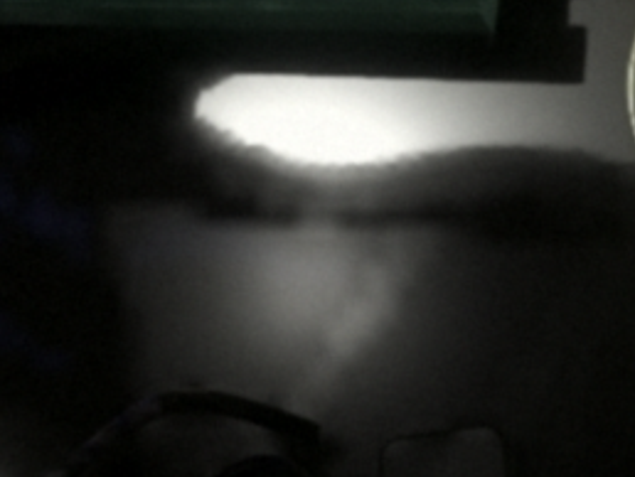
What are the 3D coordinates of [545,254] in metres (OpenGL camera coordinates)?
(0.052, -0.004, -0.255)

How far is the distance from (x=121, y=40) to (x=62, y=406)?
3.67 inches

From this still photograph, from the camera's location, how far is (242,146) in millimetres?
290

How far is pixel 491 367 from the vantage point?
0.253m

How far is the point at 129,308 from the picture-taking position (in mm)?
289

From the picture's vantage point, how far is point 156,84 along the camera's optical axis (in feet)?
0.999

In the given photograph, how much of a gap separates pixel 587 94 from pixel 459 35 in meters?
0.035

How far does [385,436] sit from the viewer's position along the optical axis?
0.257 m

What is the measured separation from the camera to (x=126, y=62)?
31.0 centimetres

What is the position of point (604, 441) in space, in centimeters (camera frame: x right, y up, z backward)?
(6.1, -4.4, -24.0)

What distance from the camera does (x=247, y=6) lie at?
0.904ft

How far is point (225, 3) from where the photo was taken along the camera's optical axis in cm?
27.7

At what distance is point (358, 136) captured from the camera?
280 millimetres

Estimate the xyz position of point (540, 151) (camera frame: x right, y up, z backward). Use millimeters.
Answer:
(53, 21, -262)
